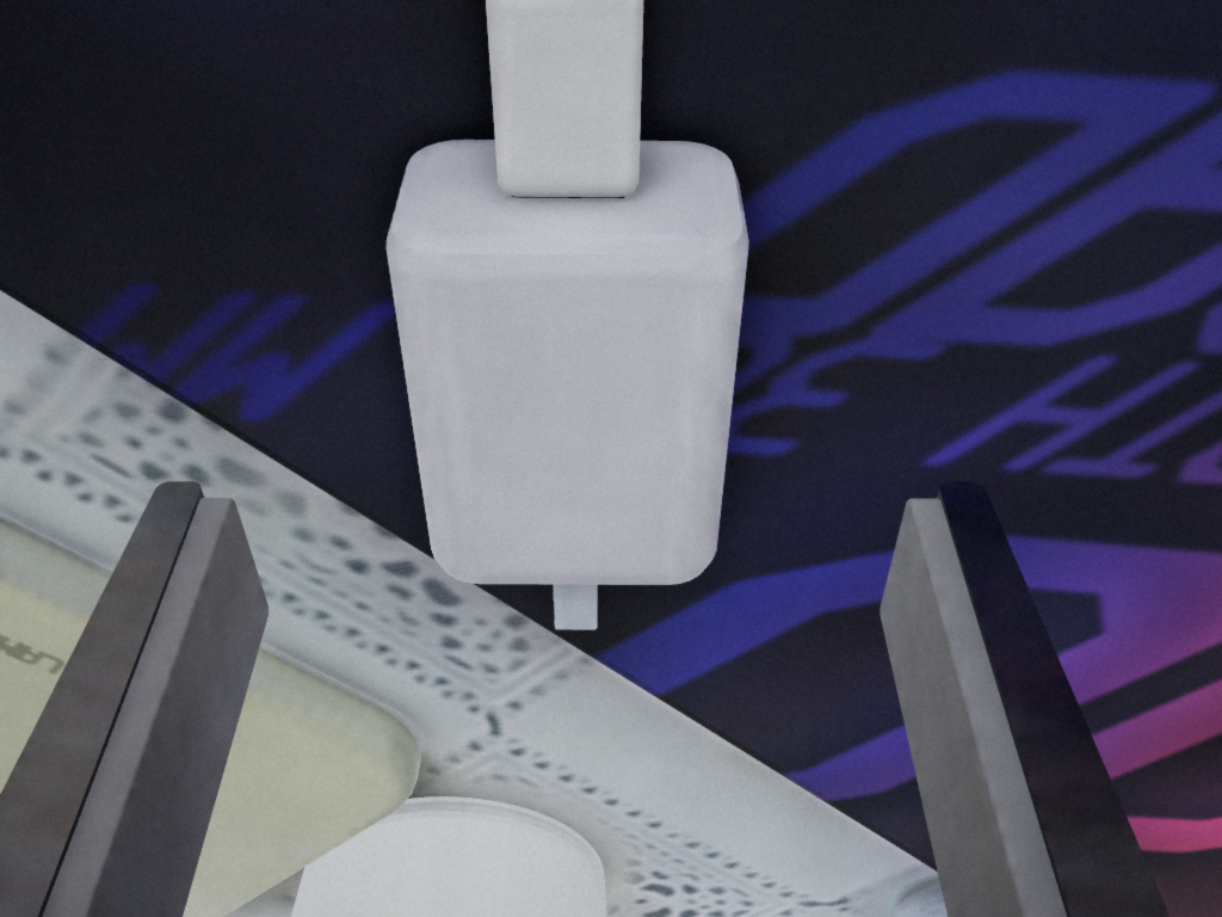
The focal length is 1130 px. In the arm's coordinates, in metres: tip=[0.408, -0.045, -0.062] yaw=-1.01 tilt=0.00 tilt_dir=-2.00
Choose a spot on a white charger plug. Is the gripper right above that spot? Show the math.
White charger plug: at (580, 478)
Where the gripper would land: (577, 410)
Offset right in the image ≈ 0.000 m
Offset up in the image ≈ -0.011 m
Image right, in the arm's axes = (cos(yaw), sin(yaw)) = (cos(-1.01), sin(-1.01)) = (0.532, -0.847)
Image up, in the arm's axes = (-sin(yaw), cos(yaw)) = (0.847, 0.532)
Move = offset right × image right + offset up × image up = 0.000 × (0.532, -0.847) + (-0.011) × (0.847, 0.532) = (-0.009, -0.006) m
Goal = tip + move = (0.408, -0.045) + (-0.009, -0.006) = (0.399, -0.051) m
Length of the move = √((-0.009)² + (-0.006)²) = 0.011 m
Lined up (within 0.02 m)? 0.011 < 0.02, so yes
